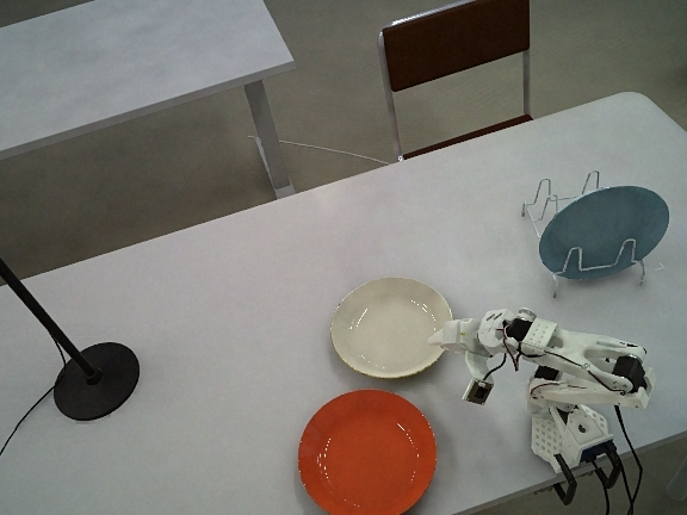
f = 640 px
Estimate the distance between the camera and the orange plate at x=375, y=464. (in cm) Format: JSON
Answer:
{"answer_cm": 93.1}
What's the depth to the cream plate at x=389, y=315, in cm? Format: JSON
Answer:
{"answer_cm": 109.4}
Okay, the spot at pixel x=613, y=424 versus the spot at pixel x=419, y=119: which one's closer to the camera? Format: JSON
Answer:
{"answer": "spot at pixel x=613, y=424"}
